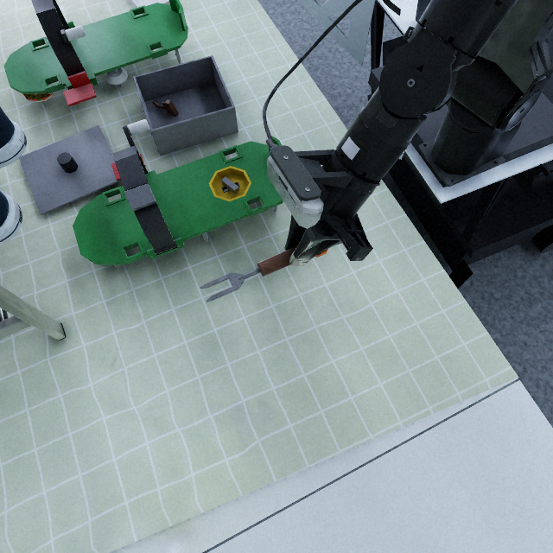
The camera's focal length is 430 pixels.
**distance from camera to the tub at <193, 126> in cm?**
61.5 cm

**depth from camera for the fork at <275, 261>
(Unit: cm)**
51.0 cm

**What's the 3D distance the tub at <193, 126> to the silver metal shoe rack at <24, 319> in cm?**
33.8 cm

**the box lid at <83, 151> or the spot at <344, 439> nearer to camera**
The spot at <344, 439>

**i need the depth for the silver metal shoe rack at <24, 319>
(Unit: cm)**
45.6 cm

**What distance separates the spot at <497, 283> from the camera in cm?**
136.0 cm

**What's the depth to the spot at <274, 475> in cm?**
47.1 cm

